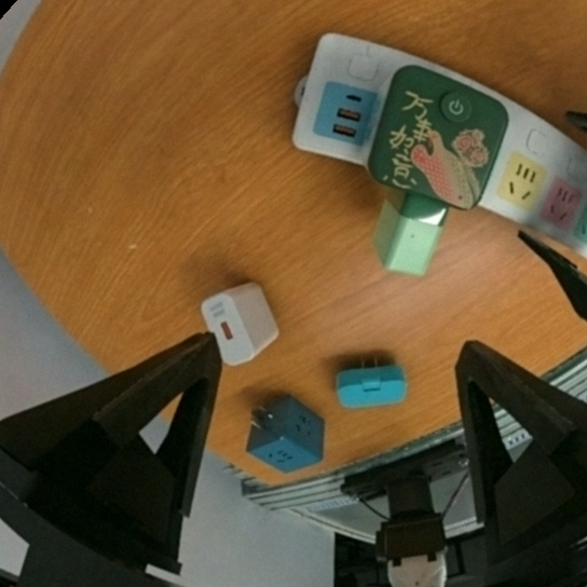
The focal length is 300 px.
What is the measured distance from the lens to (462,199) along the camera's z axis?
11.7 centimetres

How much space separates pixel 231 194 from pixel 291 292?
94 mm

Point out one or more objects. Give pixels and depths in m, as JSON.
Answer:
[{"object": "white charger plug", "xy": [247, 330], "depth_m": 0.208}, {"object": "light blue plug", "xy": [363, 383], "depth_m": 0.254}, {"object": "dark green plug", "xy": [418, 111], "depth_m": 0.102}]

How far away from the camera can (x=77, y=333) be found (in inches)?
12.92

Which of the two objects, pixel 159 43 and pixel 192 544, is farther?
pixel 192 544

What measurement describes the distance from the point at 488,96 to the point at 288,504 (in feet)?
2.102

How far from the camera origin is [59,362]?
1.201ft

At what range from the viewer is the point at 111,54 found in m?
0.167

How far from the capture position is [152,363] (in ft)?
0.238

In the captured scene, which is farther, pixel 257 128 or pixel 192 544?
pixel 192 544

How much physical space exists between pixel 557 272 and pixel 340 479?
43.3 centimetres

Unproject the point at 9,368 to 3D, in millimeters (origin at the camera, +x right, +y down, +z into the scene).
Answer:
(-406, 97, 288)

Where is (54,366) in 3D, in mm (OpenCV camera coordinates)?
(-368, 104, 355)

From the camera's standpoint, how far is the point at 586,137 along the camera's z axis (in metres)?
0.140

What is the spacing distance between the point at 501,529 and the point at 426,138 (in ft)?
0.471

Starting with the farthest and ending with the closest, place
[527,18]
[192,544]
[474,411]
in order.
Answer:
[192,544], [527,18], [474,411]

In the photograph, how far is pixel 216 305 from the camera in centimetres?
20.9

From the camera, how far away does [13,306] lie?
0.330 meters
